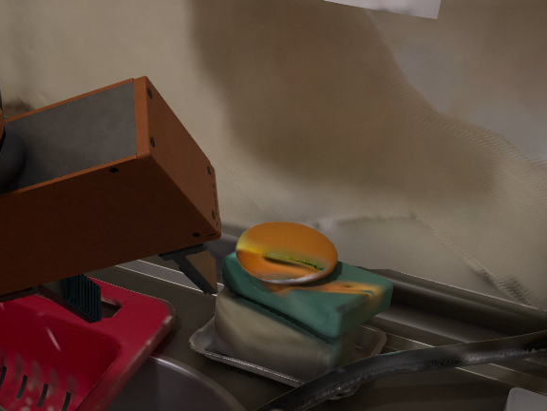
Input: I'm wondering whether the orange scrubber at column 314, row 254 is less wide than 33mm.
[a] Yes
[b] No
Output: b
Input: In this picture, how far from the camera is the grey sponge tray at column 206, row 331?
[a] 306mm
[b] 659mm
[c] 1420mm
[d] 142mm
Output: b
